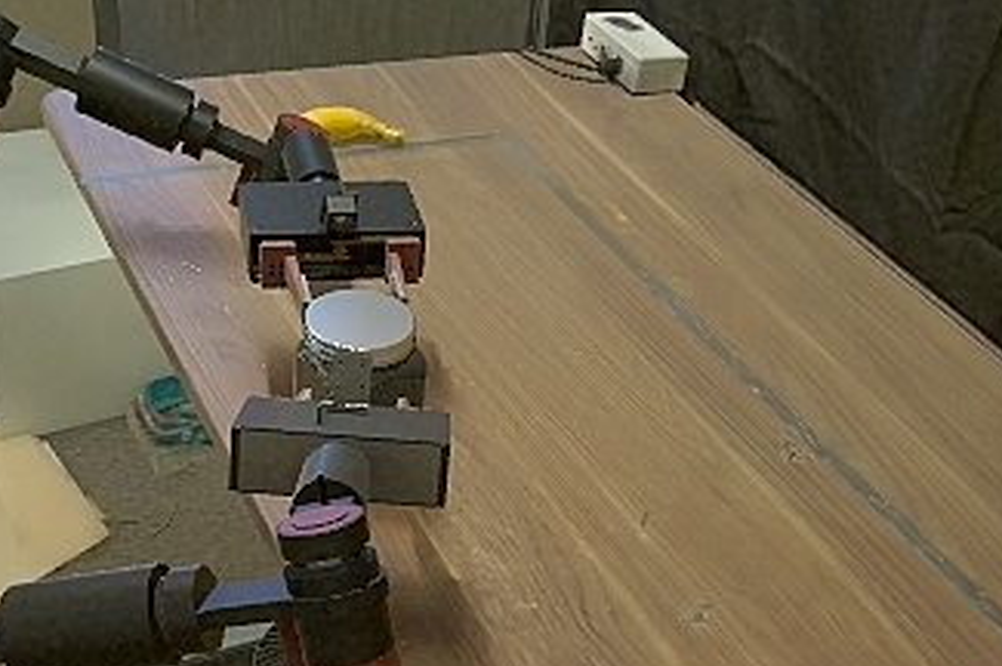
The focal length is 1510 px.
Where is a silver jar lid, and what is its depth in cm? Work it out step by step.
Pixel: (331, 331)
Edges: (302, 328), (416, 328)
Apparent span = 416 − 302 = 114 px
Physical span ≈ 8.3 cm
Distance = focal length × physical span ÷ apparent span = 1510 × 8.3 ÷ 114 = 109.9 cm
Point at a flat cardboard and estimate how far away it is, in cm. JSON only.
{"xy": [13, 479], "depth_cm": 249.3}
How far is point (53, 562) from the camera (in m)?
2.349
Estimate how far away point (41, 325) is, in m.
2.477
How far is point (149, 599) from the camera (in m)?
0.847
